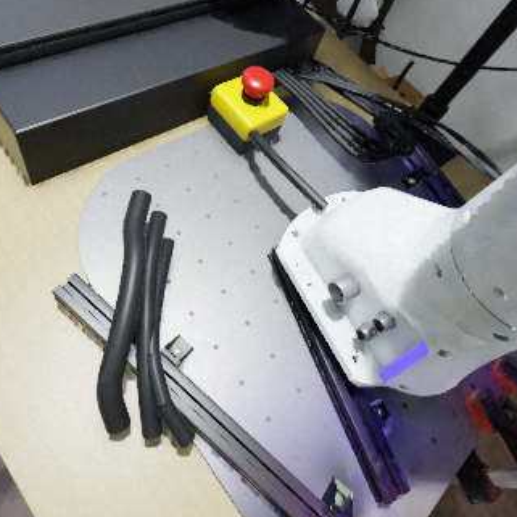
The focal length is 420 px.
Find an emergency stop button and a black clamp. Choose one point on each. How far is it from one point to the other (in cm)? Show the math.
Emergency stop button: pixel (260, 111), depth ≈ 49.2 cm
Black clamp: pixel (488, 483), depth ≈ 45.8 cm
Gap in the image plane ≈ 49.0 cm
Depth gap = 49.2 - 45.8 = 3.4 cm
Straight-line distance = √(gap in the image plane² + depth gap²) = √(49.0² + 3.4²) = 49.1 cm
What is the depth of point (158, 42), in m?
0.47
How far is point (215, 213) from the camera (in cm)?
47.4
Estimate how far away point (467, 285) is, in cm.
27.9
